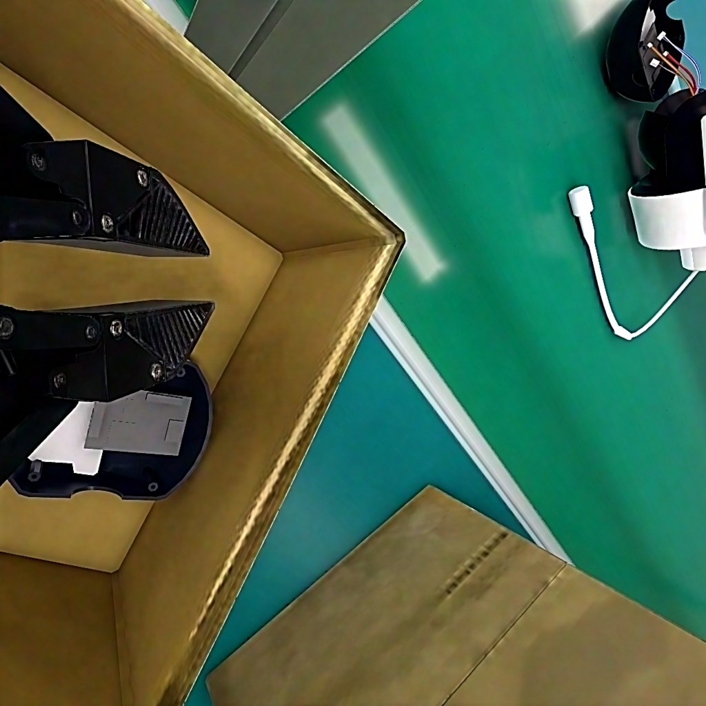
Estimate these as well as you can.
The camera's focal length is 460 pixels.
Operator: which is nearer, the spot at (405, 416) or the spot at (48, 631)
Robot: It looks like the spot at (48, 631) is nearer.
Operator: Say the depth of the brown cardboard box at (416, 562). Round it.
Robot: About 39 cm from the camera.
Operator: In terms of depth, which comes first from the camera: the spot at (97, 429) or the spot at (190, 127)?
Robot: Looks like the spot at (190, 127).
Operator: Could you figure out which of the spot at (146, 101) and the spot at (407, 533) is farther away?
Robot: The spot at (407, 533) is further.
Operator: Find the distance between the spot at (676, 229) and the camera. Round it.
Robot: Maybe 52 cm.
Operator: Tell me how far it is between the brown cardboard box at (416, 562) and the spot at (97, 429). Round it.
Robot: Straight line: 27 cm.
